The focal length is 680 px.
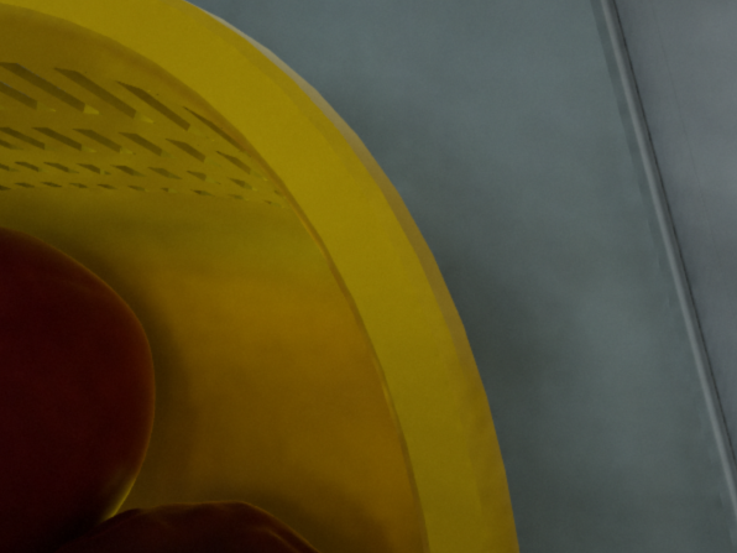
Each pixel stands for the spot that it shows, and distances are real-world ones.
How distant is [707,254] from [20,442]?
183 millimetres

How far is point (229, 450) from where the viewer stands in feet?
0.514

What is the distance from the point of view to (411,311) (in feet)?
0.152

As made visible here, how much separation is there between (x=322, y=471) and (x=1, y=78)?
0.093 meters

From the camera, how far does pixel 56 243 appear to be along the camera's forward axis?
173mm

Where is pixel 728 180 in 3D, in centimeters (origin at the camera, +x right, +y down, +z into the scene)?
(11.0, -2.9, 19.5)

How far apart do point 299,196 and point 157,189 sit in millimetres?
92

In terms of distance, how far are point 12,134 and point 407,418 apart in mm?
96

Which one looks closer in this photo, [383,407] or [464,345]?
[464,345]

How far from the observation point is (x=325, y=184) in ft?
0.160

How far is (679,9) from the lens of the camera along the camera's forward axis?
19.6 centimetres

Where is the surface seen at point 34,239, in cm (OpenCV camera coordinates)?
(-6.6, -0.8, 14.7)

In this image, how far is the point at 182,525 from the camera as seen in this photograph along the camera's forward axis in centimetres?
12.6

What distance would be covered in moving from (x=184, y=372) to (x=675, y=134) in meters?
0.156

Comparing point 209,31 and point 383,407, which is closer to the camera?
point 209,31

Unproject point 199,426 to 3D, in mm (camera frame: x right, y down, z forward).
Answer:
(-37, 33, 160)

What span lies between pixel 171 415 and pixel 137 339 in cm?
2.4

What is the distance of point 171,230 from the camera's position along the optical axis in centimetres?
15.2

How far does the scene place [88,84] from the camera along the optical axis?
3.25 inches

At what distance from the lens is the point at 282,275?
0.473ft
